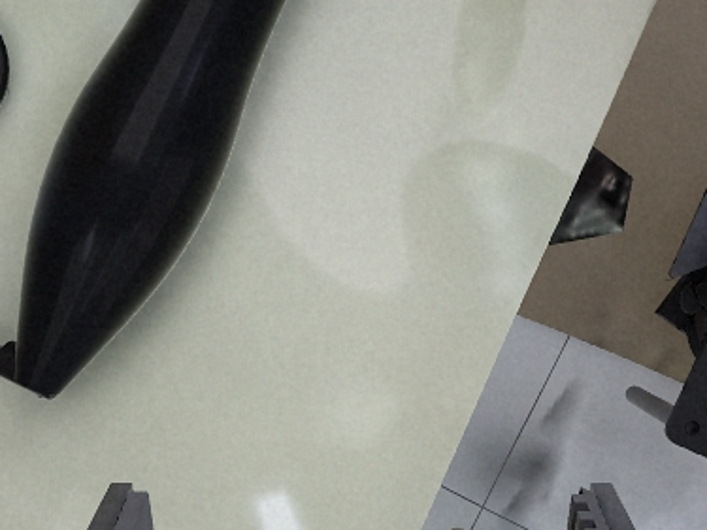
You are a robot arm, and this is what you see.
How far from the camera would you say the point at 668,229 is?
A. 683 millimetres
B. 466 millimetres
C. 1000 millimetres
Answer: C.
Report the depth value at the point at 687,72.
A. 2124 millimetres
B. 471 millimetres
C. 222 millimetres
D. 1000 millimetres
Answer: D.
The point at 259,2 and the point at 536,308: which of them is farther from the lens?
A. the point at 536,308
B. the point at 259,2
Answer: A.
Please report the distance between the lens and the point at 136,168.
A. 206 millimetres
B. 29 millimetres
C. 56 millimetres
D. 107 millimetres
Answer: A.
